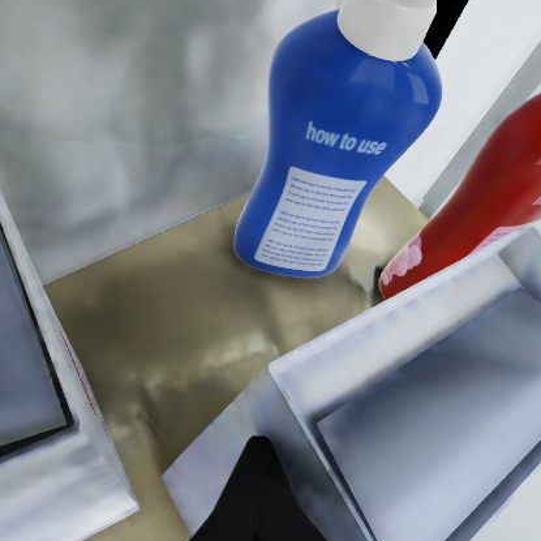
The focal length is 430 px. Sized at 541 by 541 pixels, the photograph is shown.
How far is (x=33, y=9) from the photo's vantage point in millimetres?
242

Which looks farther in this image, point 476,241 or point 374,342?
point 476,241

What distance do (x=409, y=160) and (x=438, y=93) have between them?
62.9 centimetres

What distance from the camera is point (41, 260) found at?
1.261ft

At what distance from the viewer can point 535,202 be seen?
0.268 m

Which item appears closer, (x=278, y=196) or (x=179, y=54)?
(x=278, y=196)

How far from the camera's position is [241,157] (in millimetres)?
468

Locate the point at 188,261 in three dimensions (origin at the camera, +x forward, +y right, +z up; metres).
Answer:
(0.368, -0.070, 0.006)

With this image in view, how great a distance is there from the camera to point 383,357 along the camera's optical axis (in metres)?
0.116

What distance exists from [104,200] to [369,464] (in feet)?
1.148

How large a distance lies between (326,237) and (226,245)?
0.099 metres

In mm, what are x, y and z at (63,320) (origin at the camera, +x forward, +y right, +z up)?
(317, -154, -38)

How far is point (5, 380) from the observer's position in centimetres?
8.7

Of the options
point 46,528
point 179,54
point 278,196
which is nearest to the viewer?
point 46,528

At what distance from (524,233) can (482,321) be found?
0.038 meters

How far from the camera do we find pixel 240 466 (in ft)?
0.274

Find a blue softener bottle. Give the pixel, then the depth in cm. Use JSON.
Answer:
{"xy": [304, 183], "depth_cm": 28.7}

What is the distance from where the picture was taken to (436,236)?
324 millimetres
